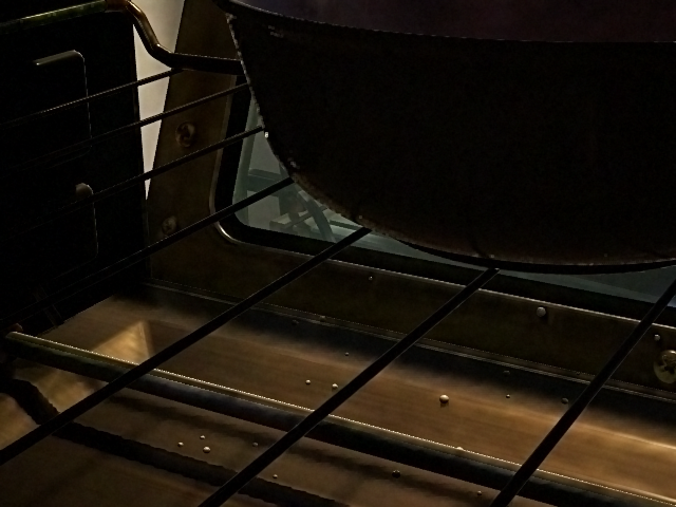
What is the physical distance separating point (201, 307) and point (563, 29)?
0.148 m

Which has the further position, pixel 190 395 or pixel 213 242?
pixel 213 242

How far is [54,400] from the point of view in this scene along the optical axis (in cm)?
30.9

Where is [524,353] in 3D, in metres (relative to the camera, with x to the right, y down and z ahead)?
(0.051, 0.027, 0.331)

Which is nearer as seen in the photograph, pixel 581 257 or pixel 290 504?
pixel 581 257

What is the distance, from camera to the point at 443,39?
0.154 m

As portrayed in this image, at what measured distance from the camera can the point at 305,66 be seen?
0.563 ft

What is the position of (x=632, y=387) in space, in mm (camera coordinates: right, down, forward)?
(74, 34, 306)

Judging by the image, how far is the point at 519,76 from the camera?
15.4 centimetres

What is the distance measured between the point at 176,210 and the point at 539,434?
152 mm

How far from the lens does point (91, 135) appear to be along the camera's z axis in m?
0.349

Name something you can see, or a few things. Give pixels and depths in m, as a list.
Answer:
- wire rack (92, 7): 0.325 m

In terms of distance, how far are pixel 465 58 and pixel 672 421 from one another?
16.2cm

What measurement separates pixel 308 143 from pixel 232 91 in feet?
0.440

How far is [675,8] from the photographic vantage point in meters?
0.247

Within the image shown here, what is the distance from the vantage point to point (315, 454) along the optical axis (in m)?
0.287

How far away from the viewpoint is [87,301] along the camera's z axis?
0.360 meters

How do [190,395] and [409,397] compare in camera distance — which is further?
[409,397]
